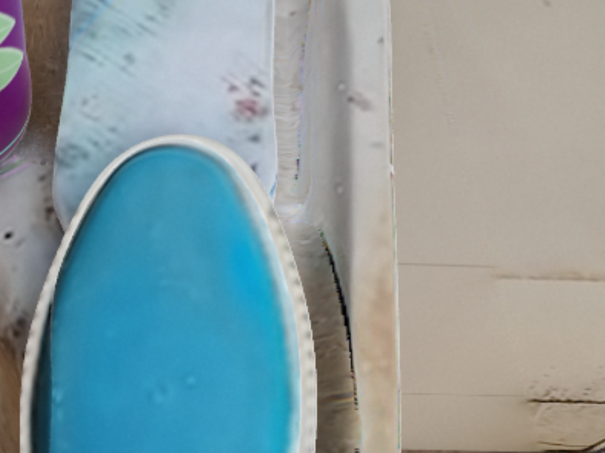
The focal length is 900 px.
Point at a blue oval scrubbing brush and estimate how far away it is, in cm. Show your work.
Position in the image: (137, 407)
Edge pixels: (20, 427), (315, 427)
Apparent span = 315 - 20 = 295 px
Physical span ≈ 6.4 cm
Distance from the camera = focal length * physical span / apparent span = 900 * 6.4 / 295 = 19.5 cm
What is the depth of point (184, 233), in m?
0.203
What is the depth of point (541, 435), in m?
1.043
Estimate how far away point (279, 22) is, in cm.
27.3
